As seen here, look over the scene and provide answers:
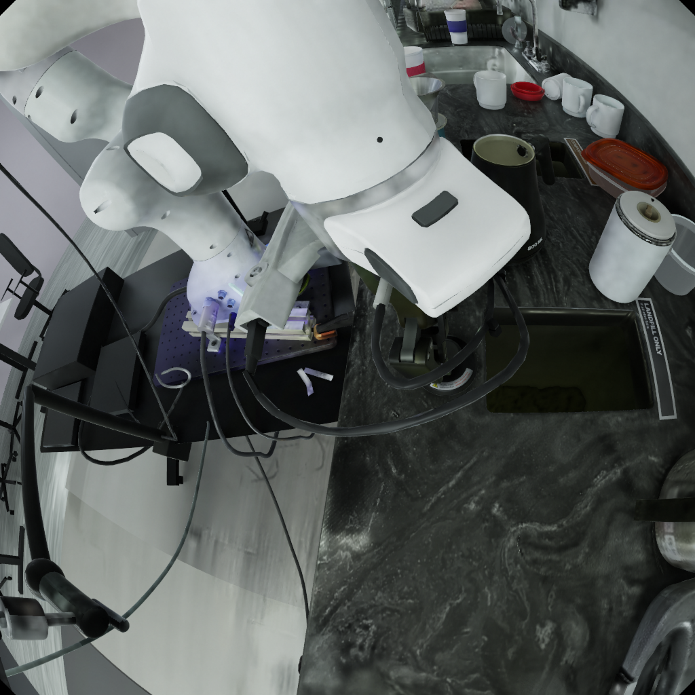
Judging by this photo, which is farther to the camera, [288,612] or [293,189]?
[288,612]

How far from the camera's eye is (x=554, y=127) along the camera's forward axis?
0.549 metres

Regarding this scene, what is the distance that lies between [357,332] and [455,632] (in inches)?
16.02

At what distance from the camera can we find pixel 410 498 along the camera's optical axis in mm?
346

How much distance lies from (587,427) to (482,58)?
1490 millimetres

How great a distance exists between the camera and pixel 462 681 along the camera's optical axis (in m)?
0.224

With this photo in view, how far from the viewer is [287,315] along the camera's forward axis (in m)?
0.204

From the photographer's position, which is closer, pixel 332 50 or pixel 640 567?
pixel 332 50

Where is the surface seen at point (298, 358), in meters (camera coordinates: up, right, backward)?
(-0.021, -0.091, -0.615)

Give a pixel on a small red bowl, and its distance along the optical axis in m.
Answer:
(525, 87), 0.631 m

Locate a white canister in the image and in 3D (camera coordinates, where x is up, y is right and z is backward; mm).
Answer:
[616,256], at (115, 338, -309)

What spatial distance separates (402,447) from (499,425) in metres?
0.118

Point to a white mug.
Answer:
(489, 89)

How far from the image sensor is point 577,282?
39.3cm

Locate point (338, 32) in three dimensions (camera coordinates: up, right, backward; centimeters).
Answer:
(10.4, -0.3, -7.4)

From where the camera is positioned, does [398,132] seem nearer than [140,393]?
Yes

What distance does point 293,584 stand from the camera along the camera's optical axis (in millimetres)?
1063

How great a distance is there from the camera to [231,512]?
4.134 ft

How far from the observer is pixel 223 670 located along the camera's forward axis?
91.5 cm

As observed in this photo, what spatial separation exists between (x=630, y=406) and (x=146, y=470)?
6.678ft
